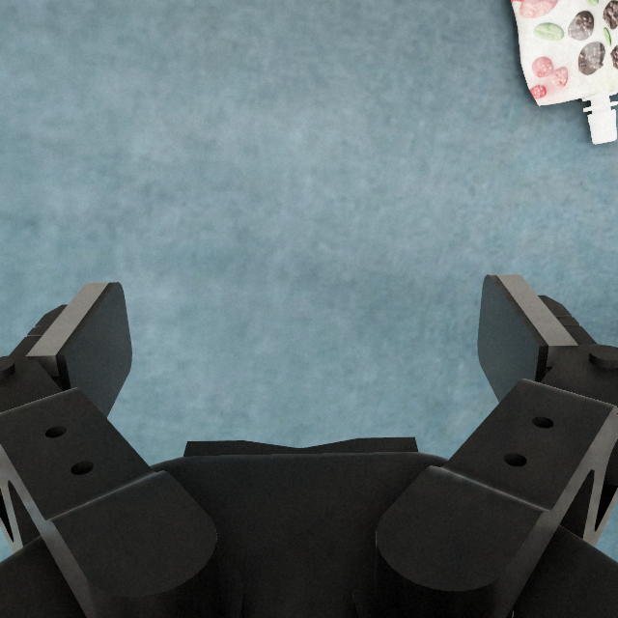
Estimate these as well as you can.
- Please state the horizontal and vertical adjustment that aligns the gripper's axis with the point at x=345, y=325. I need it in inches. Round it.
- 1in right / 5in down
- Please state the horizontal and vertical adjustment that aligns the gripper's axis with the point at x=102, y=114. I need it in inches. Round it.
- 5in left / 0in up
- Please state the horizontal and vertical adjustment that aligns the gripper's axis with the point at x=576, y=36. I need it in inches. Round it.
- 6in right / 2in up
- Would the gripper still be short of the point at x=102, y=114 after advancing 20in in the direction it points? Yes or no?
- no
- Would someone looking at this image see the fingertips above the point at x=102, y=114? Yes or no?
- no
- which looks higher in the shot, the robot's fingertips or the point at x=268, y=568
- the robot's fingertips
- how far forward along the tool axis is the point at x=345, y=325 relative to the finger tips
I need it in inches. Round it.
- 9in
